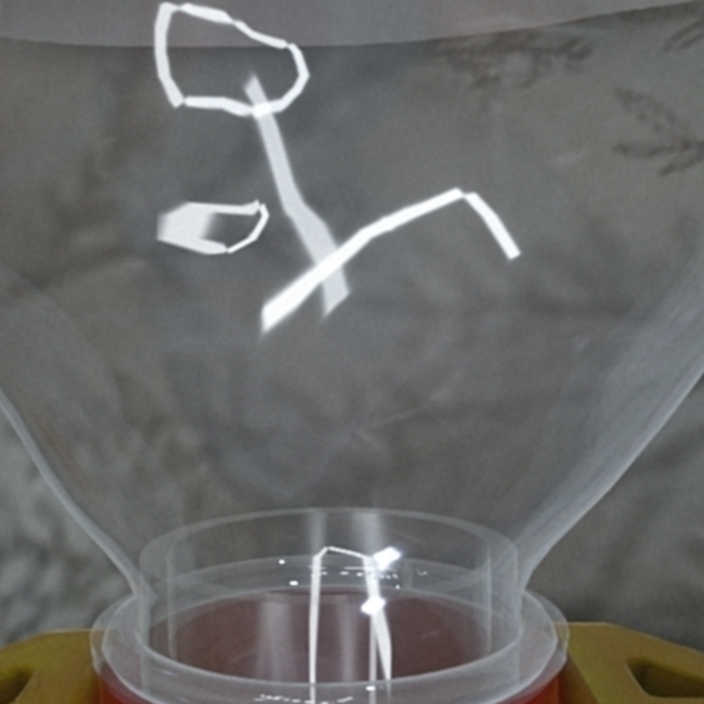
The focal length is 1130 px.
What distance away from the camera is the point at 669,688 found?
0.262 feet

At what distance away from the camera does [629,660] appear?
8.1 centimetres

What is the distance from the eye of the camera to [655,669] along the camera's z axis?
0.080 meters

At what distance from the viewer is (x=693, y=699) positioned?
74 mm

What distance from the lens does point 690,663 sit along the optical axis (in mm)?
80

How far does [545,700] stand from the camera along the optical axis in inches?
3.15
